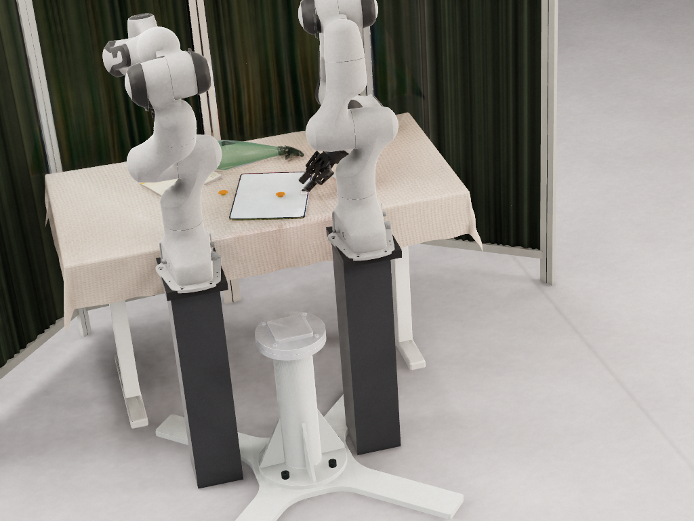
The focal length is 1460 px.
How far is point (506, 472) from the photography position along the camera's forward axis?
4415mm

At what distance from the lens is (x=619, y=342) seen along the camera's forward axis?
4.973 m

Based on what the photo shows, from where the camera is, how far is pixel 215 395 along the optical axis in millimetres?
4288

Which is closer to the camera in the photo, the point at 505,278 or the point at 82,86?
the point at 82,86

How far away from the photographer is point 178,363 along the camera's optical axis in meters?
4.267

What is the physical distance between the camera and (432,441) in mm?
4570

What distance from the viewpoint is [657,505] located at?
4245 millimetres

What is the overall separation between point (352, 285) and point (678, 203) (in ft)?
6.738

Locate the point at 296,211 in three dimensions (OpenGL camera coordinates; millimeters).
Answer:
(-152, 145, -4396)

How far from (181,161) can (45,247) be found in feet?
3.924

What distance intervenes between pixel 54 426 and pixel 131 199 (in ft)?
2.661

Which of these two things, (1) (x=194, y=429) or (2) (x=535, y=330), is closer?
(1) (x=194, y=429)

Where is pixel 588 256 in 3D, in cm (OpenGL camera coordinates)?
(90.3, 1.4, -547.7)

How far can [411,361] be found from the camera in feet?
16.088

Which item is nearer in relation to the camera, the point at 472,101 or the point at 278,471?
the point at 278,471

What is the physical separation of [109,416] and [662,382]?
180.7 centimetres

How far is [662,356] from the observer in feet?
16.038

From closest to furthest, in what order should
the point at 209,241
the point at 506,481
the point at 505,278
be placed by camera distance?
the point at 209,241, the point at 506,481, the point at 505,278

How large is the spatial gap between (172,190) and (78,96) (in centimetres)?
96.6

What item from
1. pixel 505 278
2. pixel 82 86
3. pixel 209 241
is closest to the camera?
pixel 209 241

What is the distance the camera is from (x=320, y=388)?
15.924ft

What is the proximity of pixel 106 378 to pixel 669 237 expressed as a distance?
2178mm

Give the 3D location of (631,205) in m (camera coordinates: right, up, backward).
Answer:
(1.125, 0.216, -5.795)
